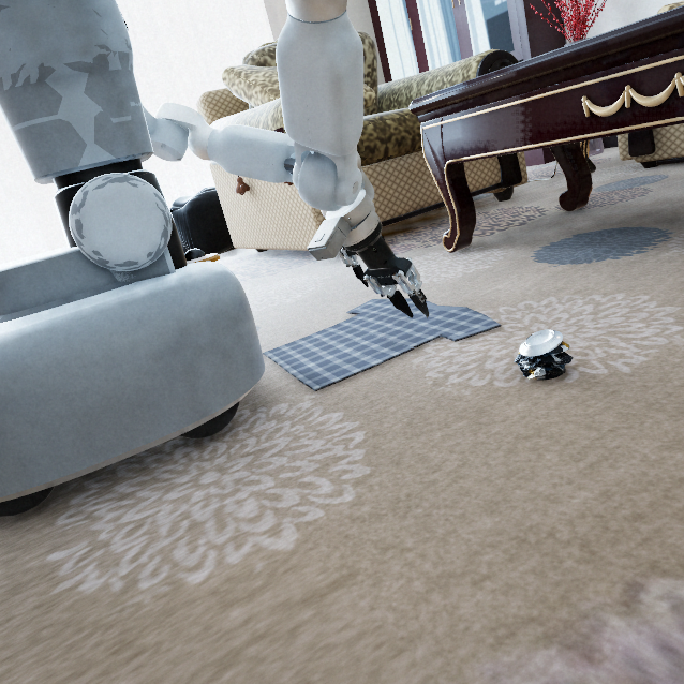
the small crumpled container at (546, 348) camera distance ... 816 mm
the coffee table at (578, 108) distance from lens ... 1297 mm
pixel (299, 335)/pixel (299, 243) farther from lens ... pixel (299, 243)
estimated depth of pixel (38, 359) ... 741 mm
